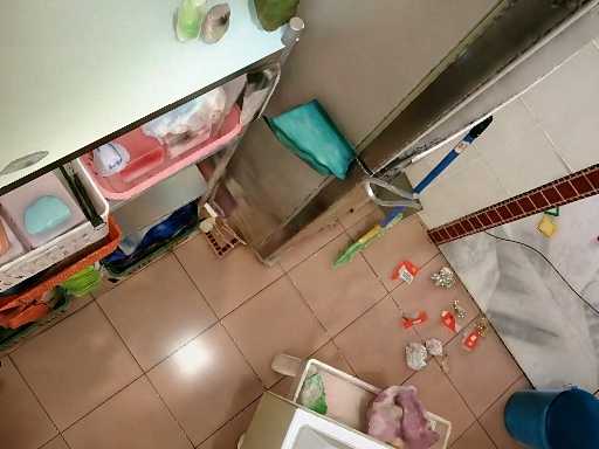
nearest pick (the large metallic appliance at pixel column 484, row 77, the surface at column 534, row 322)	large metallic appliance at pixel column 484, row 77
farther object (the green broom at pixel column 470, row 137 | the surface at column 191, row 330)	surface at column 191, row 330
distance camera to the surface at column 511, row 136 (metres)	1.40
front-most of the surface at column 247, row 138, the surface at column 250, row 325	surface at column 247, row 138
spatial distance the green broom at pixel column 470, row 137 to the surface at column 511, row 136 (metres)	0.36
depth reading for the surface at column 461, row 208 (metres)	1.77
